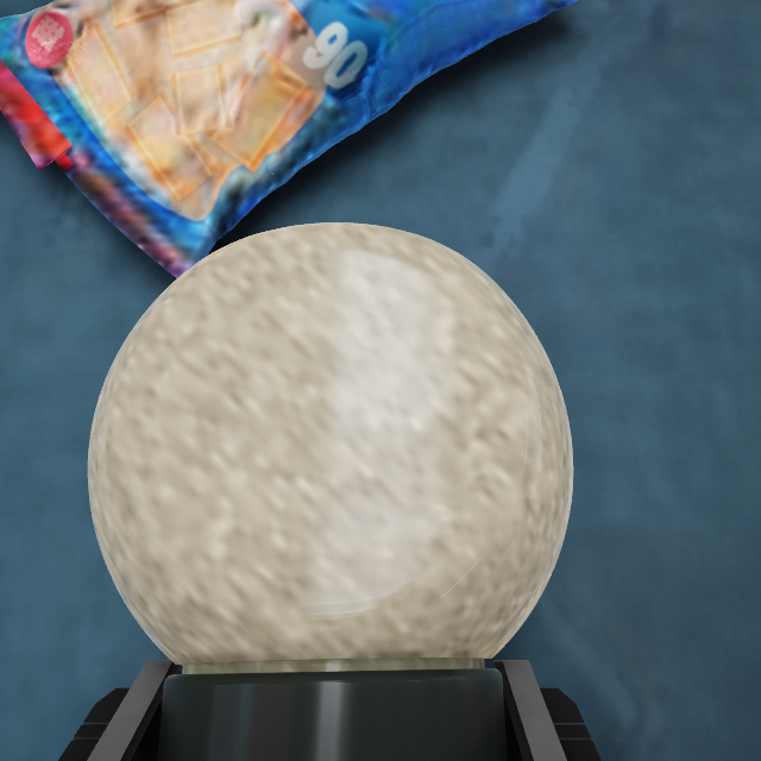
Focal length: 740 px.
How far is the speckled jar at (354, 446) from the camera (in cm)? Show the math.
Actual size ≈ 8.1 cm
Edges: (88, 451), (571, 442)
Size in pixels = √((571 - 88)² + (451 - 442)²) = 483 px
Distance from the camera = focal length · actual size / size in pixels = 740 · 8.1 / 483 = 12.4 cm
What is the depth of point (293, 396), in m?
0.12
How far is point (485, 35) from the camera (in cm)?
23.6
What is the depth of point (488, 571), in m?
0.11
